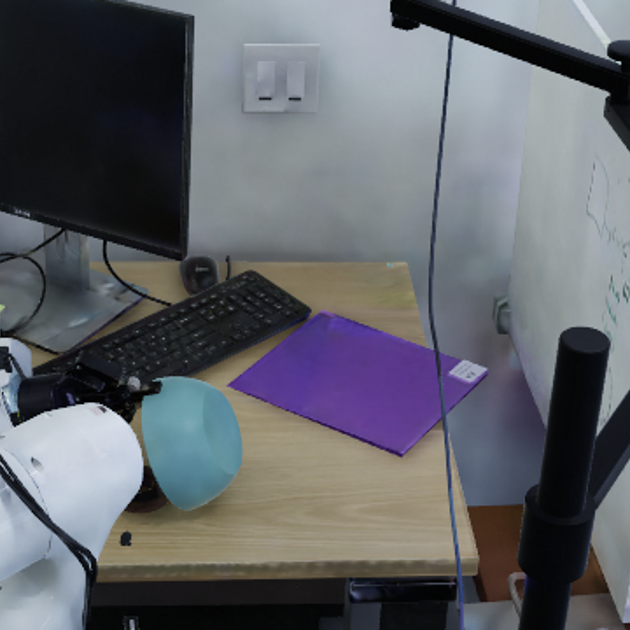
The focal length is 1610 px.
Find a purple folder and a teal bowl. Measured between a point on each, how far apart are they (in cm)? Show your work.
Purple folder: pixel (352, 389), depth ~ 226.4 cm
Teal bowl: pixel (193, 450), depth ~ 193.3 cm
Gap in the image plane ~ 20.6 cm
Depth gap = 226.4 - 193.3 = 33.1 cm
Straight-line distance = sqrt(gap in the image plane**2 + depth gap**2) = sqrt(20.6**2 + 33.1**2) = 39.0 cm
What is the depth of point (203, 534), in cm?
199.2
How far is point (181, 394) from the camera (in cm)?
196.1
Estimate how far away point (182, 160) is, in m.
2.157
